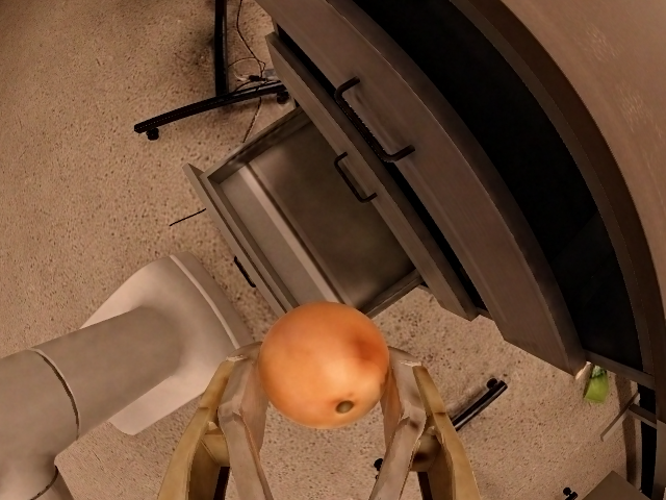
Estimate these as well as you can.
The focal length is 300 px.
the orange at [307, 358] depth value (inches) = 4
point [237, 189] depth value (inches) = 31
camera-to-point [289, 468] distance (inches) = 37
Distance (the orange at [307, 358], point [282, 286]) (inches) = 25
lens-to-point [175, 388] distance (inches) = 25
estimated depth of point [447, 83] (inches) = 12
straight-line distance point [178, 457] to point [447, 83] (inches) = 16
